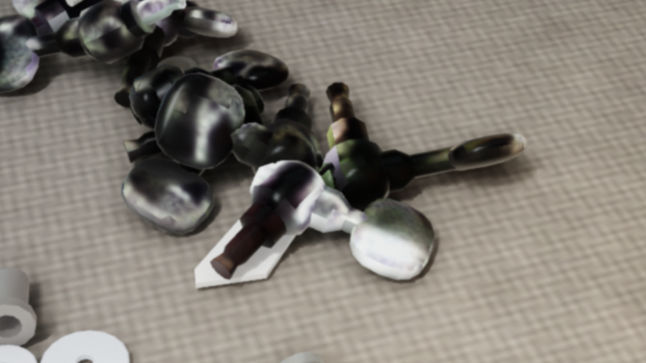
From this vantage point, how far off is the point at (x=55, y=362)? Answer: 27.6 cm
Would the point at (x=116, y=17) be more than 18 cm from the camera in this shot? (yes/no) Answer: yes
Roughly how far is the point at (x=159, y=149) from the point at (x=116, y=17) in the actual scene? Answer: 3.6 cm
Determine whether the point at (x=328, y=90) is located at a distance greater than 50 cm from the camera. (yes/no) Answer: no
Figure out whether the point at (x=339, y=120) or the point at (x=10, y=355) is nearer the camera. Answer: the point at (x=10, y=355)
